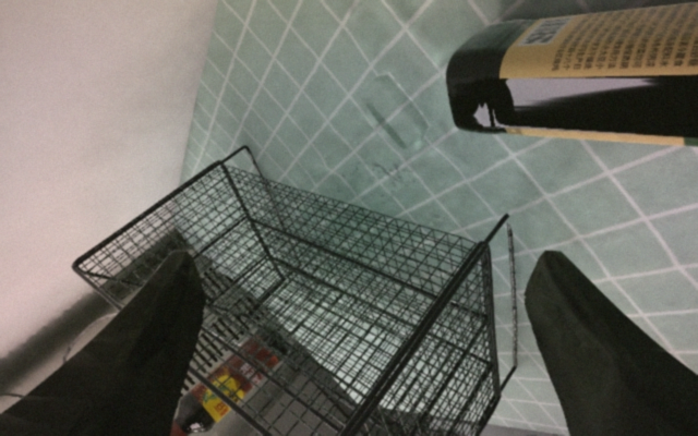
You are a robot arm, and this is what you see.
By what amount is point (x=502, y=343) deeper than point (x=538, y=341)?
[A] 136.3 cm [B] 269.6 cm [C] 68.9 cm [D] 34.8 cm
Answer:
D
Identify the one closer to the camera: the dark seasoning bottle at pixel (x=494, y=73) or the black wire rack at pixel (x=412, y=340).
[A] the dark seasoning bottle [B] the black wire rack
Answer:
A
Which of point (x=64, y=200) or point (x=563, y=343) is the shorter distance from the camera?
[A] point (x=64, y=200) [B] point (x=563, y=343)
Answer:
B
